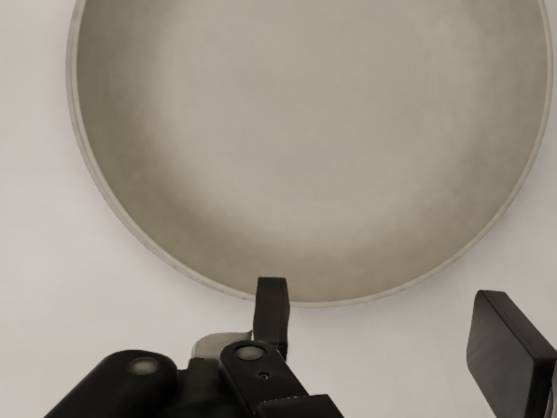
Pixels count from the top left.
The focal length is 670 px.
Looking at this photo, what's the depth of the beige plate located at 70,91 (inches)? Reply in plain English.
Along the camera's viewing axis, the beige plate located at 70,91 is 11.7 in out.

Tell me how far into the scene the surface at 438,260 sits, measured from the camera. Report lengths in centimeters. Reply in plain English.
The surface at 438,260 sits 29.8 cm from the camera.

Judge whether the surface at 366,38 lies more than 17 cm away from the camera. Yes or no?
Yes

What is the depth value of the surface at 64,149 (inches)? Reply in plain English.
The surface at 64,149 lies at roughly 13.4 in from the camera.

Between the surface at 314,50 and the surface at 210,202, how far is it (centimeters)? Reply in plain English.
The real-world distance between the surface at 210,202 and the surface at 314,50 is approximately 9.3 cm.

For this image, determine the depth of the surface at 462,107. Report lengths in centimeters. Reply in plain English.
The estimated depth of the surface at 462,107 from the camera is 33.3 cm.

